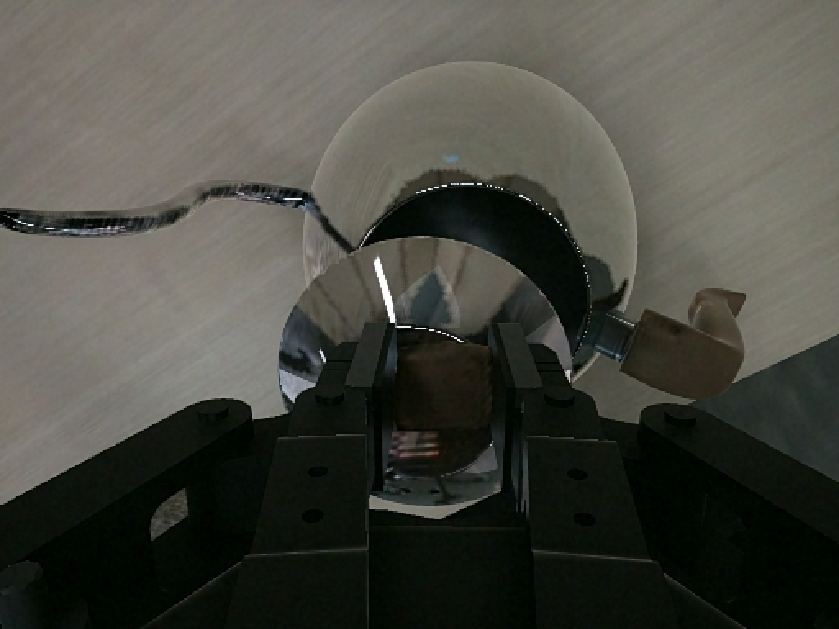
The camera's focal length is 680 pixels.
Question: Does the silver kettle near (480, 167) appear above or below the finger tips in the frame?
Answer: Above

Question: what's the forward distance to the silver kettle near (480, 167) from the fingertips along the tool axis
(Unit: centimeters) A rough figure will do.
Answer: About 8 centimeters

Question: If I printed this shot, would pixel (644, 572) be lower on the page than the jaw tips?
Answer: Yep

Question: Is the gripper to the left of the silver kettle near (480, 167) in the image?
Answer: Yep

